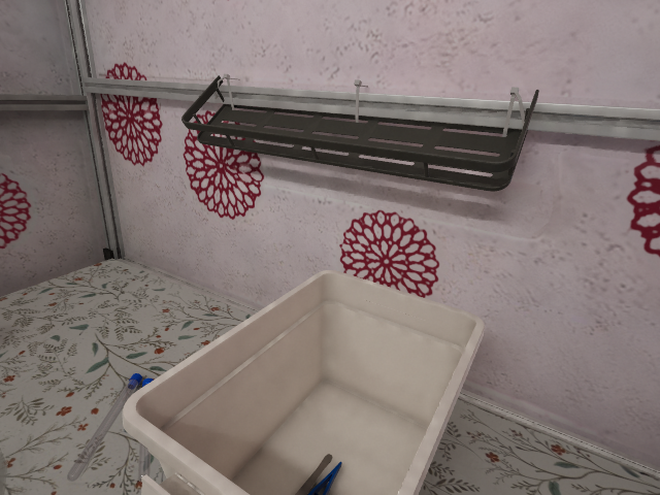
Which of the white plastic bin seen at (x=343, y=343) or the metal tweezers seen at (x=307, y=485) is the shorter distance from the camera? Return JSON.
Answer: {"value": "metal tweezers"}
What is the true 3D distance from the spot at pixel (x=22, y=104) to the white plastic bin seen at (x=343, y=343), in centimetres? Return JSON.
Answer: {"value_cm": 77.8}
What distance separates the clear tube seen at (x=100, y=431) from the camera, in centimetres? Return JSON.
Answer: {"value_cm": 46.8}
